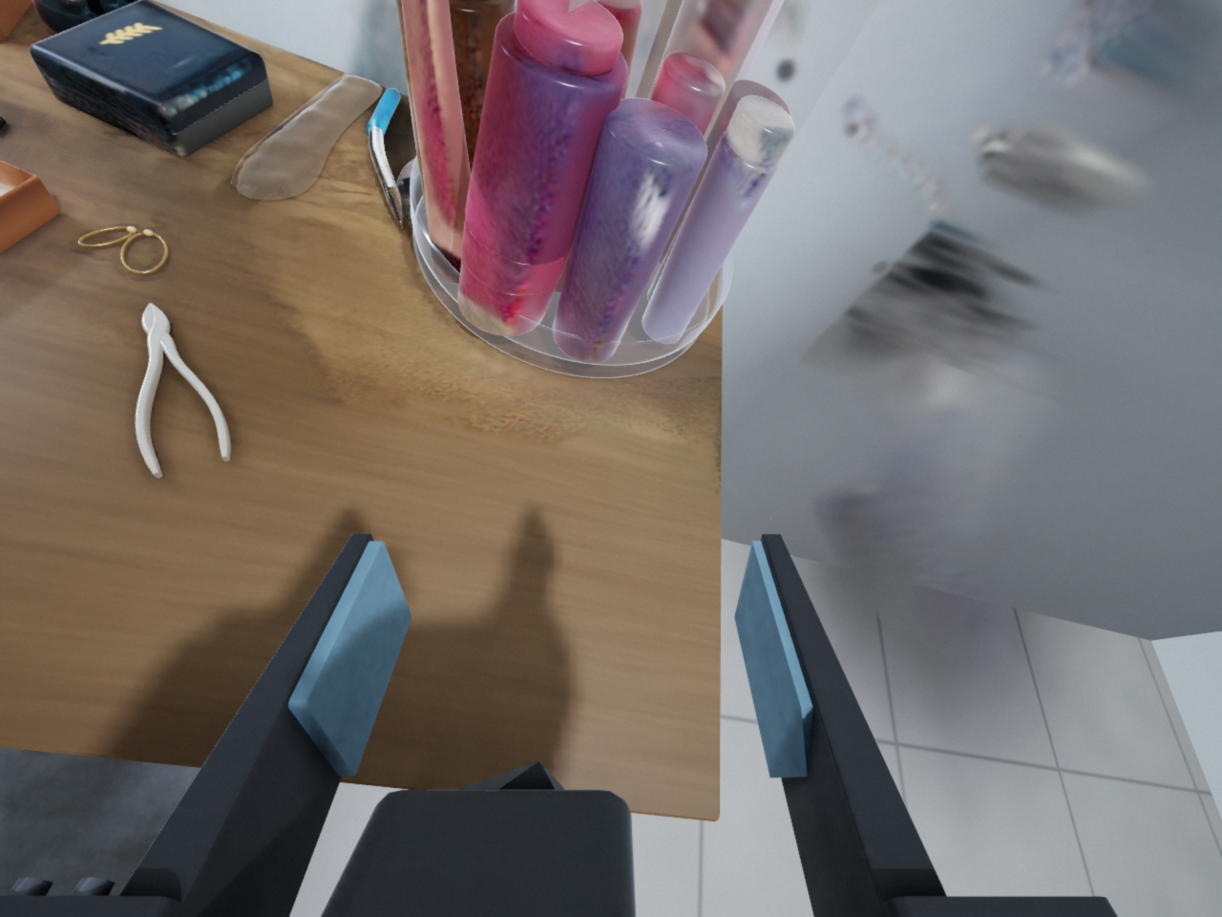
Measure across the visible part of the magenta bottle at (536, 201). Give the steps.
Physical size ≈ 13.6 cm
Opposite edges: (517, 314), (568, 13)
Apparent size = √((568 − 517)² + (314 − 13)²) = 305 px
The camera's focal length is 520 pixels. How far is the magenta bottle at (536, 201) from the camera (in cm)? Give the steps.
Depth = focal length × physical size / apparent size = 520 × 13.6 / 305 = 23.2 cm
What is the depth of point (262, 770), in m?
0.081
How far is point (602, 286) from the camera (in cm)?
26.5
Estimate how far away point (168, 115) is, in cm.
30.2
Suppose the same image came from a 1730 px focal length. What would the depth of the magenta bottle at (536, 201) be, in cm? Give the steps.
Depth = focal length × physical size / apparent size = 1730 × 13.6 / 305 = 77.1 cm
